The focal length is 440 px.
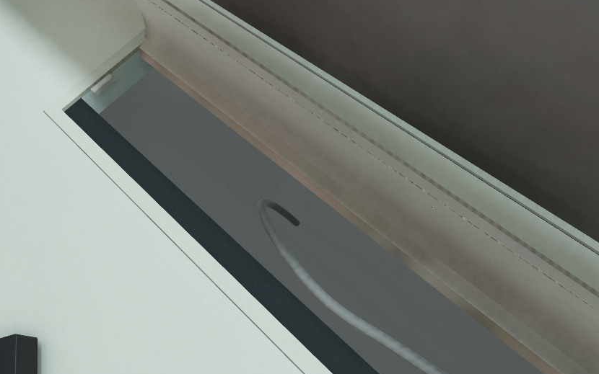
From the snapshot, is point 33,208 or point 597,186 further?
point 33,208

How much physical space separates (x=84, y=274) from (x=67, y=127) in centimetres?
11.3

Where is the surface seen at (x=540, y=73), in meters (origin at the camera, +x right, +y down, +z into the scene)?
(0.090, -0.042, 0.168)

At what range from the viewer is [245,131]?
0.964 ft

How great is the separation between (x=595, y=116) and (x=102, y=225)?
10.28 inches

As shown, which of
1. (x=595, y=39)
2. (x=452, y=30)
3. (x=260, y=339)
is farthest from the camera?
(x=260, y=339)

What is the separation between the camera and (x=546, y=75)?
0.166m

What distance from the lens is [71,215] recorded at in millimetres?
279

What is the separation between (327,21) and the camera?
238 mm

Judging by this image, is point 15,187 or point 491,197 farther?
point 15,187

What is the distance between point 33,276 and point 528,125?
0.281 m

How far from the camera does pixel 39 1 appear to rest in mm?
372

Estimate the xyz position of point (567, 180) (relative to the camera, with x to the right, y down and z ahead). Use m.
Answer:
(0.120, -0.003, 0.201)

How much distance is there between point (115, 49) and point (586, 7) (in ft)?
1.013

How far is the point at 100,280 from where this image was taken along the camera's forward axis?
258 mm

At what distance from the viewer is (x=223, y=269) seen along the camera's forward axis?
0.252 m

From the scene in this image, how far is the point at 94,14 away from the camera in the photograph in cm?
35.7
